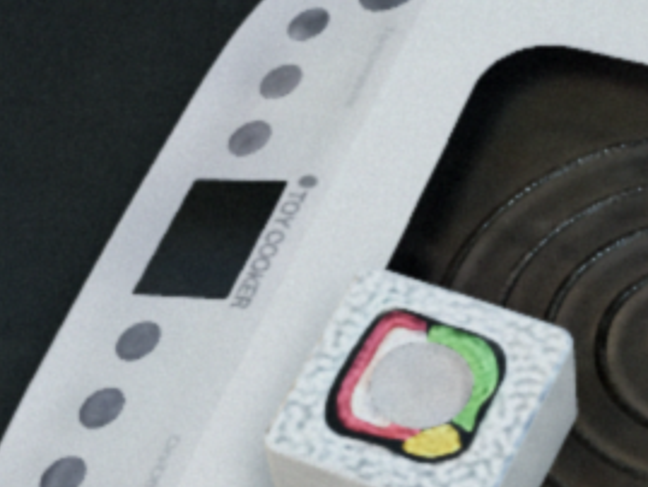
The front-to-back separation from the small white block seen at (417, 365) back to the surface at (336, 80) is 3 inches.
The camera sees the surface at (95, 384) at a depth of 16 inches.
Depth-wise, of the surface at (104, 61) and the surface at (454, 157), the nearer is the surface at (454, 157).
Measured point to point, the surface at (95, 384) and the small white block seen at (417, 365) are 3 inches apart.
